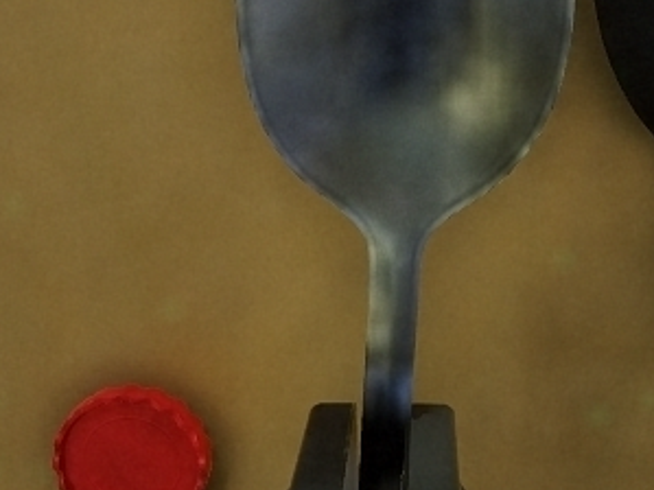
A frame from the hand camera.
**Question:** Report the depth value at the red chip near 101,445. (in inches) Just the number.
**Answer:** 6.9

**Question:** Camera-to-spot at 539,467 range (inches)? Just the number.
**Answer:** 6.8

**Question:** Ranking the spot at 237,320 and the spot at 353,171 by distance from the camera, which comes out farther?
**Answer:** spot at 237,320

**Question:** Looking at this photo, what's the depth of the spot at 130,57 (inches)? Just the number.
**Answer:** 6.3

**Question:** Tell me if the spot at 154,22 is beyond 11 inches from the camera. Write 1 for yes and 0 for no.
**Answer:** 0

**Question:** If you measured straight from the red chip near 101,445 to the spot at 237,320 with a ruler, what would you get (inches)? Just the number.
**Answer:** 1.5

**Question:** The spot at 42,208 is less than 10 inches from camera, true? Write 1 for yes and 0 for no.
**Answer:** 1

